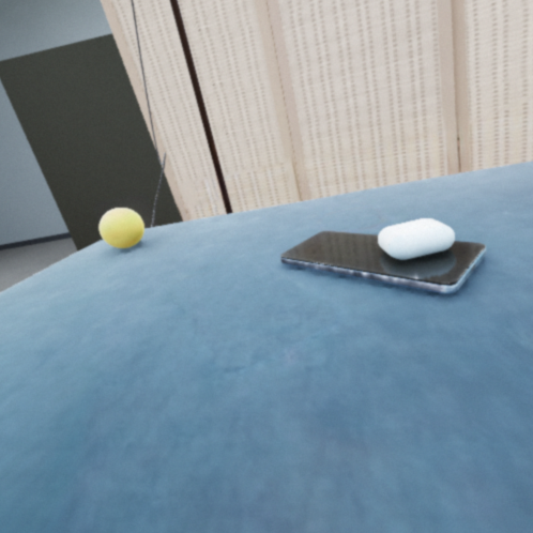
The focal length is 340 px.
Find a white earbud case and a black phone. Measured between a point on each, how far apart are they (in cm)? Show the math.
White earbud case: pixel (394, 240), depth ≈ 26.0 cm
Black phone: pixel (356, 247), depth ≈ 30.9 cm
Offset across the image ≈ 1.9 cm
Depth offset = 30.9 - 26.0 = 4.9 cm
Distance = sqrt(offset across the image^2 + depth offset^2) = sqrt(1.9^2 + 4.9^2) = 5.3 cm
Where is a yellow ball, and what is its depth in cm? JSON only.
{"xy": [119, 228], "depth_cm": 49.3}
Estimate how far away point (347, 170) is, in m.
1.09
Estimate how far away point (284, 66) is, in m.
1.02
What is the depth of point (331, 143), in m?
1.08
